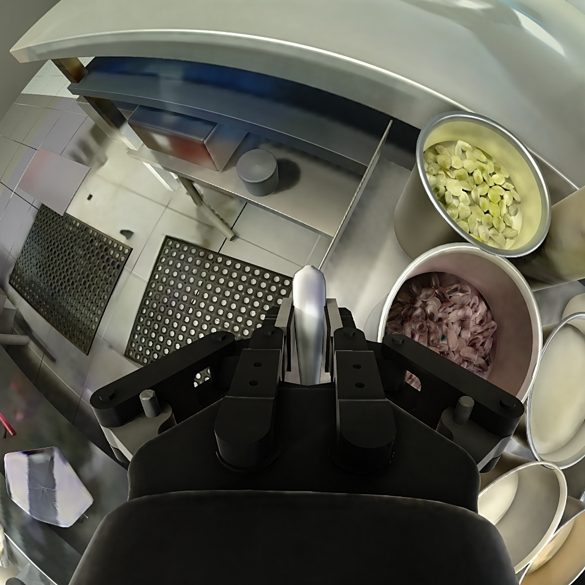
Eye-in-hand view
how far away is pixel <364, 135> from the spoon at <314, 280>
35.3 centimeters
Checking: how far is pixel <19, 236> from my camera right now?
115.6 centimeters
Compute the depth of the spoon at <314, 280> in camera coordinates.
14.2 centimeters
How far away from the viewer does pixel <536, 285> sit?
21.7 centimeters
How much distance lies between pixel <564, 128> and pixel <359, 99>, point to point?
21.5 centimeters
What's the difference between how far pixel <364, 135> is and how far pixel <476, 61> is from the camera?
20.4 centimeters
